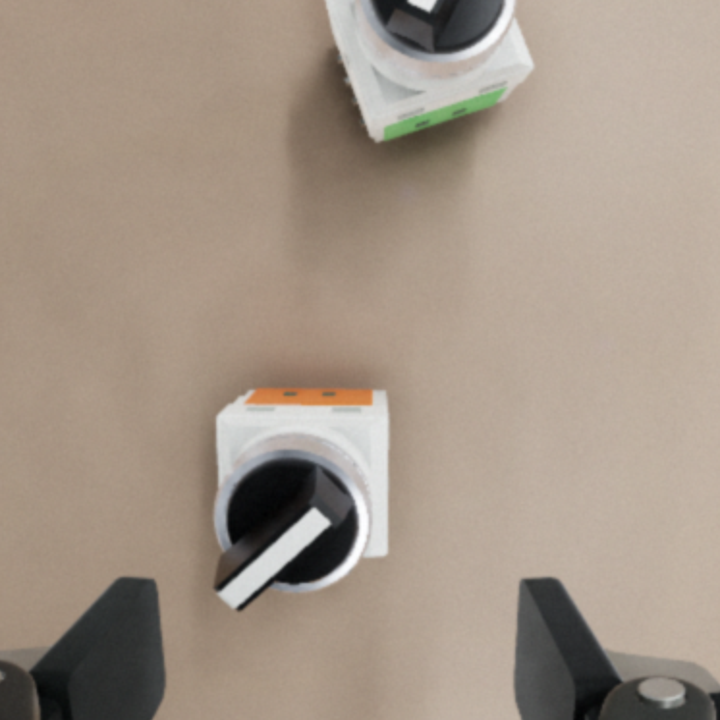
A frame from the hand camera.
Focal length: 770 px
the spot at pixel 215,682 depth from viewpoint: 0.202 meters
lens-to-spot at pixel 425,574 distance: 0.196 meters
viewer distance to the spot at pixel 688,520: 0.193 meters
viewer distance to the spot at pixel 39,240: 0.187 meters
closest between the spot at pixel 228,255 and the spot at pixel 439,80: the spot at pixel 439,80
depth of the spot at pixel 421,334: 0.188 meters
